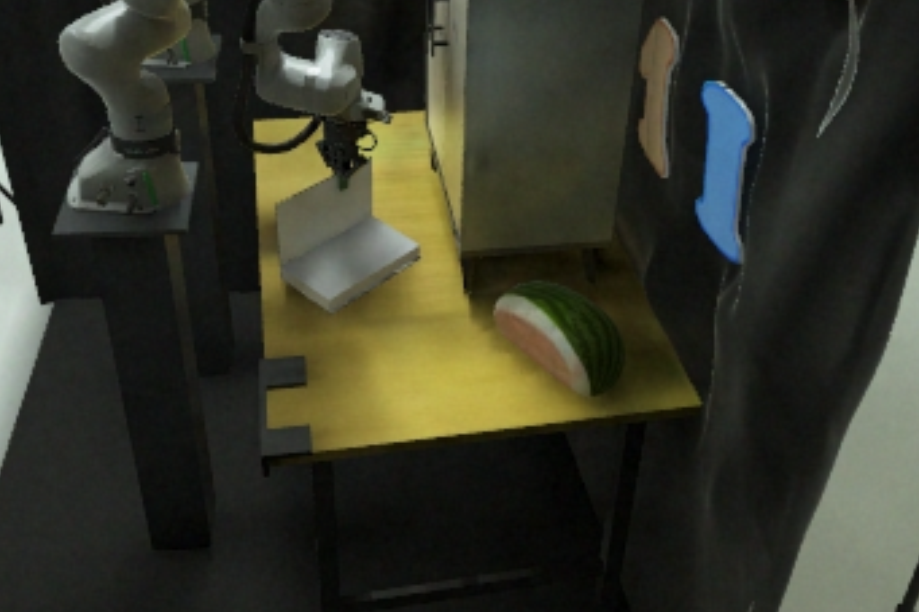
- Give me a length estimate for the halved watermelon.
- Roughly 0.27 m
- Before I do anything, I need to know how wide the halved watermelon is.
- Roughly 0.15 m
- Of the open book and the halved watermelon, which has the smaller depth?
- The halved watermelon
- From this vantage point, how far off is the grey cabinet?
- Roughly 2.00 m
- What's the straight distance from the halved watermelon seen at (580, 354) over to the grey cabinet seen at (524, 63)?
- Roughly 0.54 m
